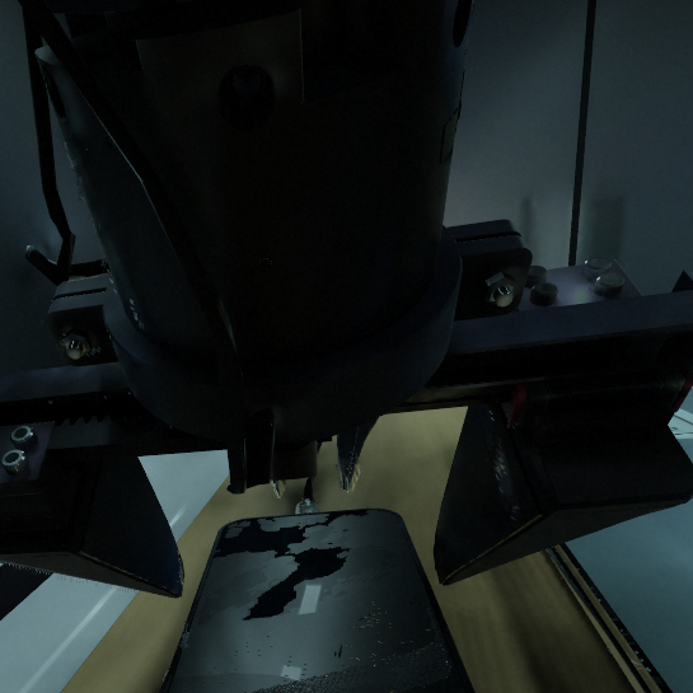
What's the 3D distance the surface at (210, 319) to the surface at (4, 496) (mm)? 68
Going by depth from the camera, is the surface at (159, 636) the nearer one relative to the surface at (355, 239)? no
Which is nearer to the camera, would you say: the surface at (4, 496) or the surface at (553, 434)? surface at (4, 496)
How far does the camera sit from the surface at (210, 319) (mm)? 74
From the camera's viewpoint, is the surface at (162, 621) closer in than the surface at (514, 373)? no
